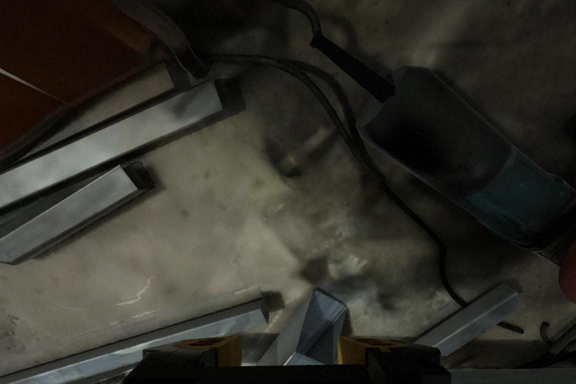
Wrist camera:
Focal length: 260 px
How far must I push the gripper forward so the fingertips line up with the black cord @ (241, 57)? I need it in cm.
5 cm
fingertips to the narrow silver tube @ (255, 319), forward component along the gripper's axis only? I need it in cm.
14 cm
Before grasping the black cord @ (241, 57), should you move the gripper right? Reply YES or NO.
NO
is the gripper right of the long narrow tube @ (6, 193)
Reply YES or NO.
YES
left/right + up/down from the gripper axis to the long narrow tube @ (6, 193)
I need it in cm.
left 25 cm, up 10 cm
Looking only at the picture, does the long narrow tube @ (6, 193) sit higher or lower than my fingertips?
higher
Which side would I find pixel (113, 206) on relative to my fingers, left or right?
left
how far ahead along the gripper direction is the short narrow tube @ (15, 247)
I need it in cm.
11 cm
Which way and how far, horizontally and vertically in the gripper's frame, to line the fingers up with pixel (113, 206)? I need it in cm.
left 17 cm, up 9 cm
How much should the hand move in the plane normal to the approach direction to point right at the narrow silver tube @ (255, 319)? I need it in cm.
left 4 cm, down 3 cm
